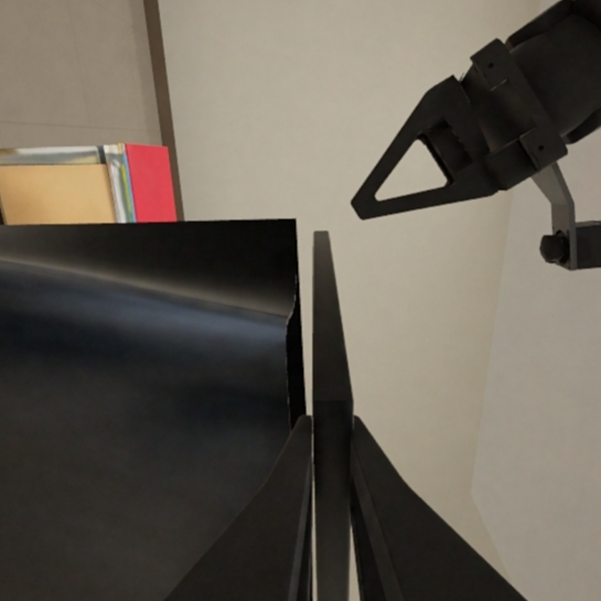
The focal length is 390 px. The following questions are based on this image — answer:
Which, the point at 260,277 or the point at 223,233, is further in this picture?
the point at 223,233

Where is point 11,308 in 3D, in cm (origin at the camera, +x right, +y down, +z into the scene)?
(-11.1, 0.2, 14.9)

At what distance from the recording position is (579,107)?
194 mm

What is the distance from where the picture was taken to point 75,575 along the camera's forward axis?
0.594 feet

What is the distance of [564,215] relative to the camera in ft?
0.73

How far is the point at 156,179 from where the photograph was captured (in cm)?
75.6

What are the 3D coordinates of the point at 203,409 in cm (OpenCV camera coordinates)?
(-3.4, 3.7, 13.9)

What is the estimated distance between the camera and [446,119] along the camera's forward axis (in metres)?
0.20

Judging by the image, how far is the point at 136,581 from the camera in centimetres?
17.8

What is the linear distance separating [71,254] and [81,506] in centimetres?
14.6

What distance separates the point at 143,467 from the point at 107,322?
0.06 m

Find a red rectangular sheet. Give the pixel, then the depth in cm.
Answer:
(141,203), 69.1 cm

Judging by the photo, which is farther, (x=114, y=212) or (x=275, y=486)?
(x=114, y=212)

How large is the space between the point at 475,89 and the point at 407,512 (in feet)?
0.77

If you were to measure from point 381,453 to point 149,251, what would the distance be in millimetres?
203

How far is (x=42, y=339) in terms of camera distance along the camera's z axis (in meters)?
0.15

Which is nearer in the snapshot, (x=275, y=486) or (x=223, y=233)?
(x=275, y=486)

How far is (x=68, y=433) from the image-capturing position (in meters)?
0.16
